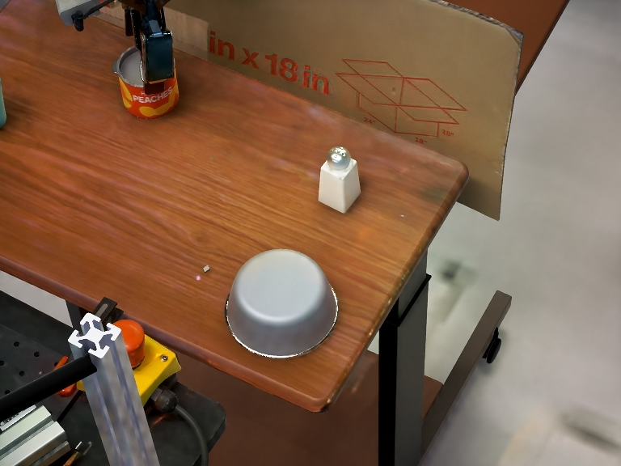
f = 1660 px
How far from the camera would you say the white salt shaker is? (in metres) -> 1.8 m from the camera.
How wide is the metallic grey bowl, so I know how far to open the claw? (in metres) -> My estimate is 0.1 m.
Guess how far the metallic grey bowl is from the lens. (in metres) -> That's 1.7 m.
